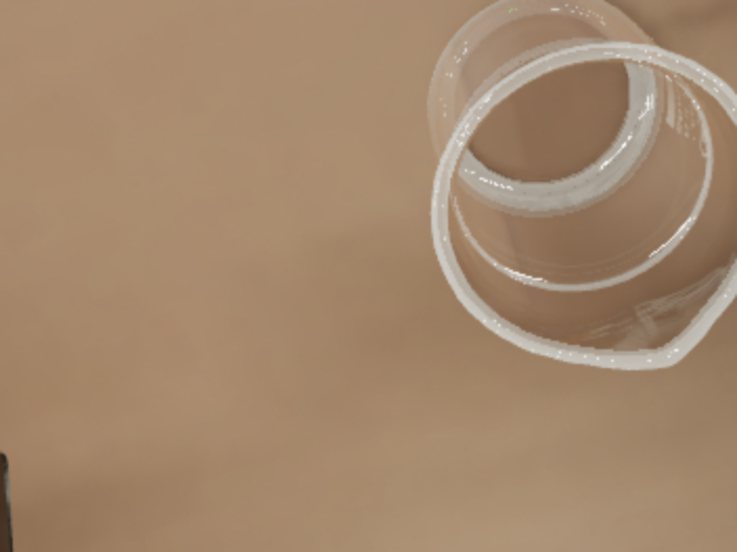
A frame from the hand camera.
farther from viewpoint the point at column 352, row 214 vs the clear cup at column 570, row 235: the point at column 352, row 214
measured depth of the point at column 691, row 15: 22.4 cm
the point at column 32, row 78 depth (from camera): 22.7 cm
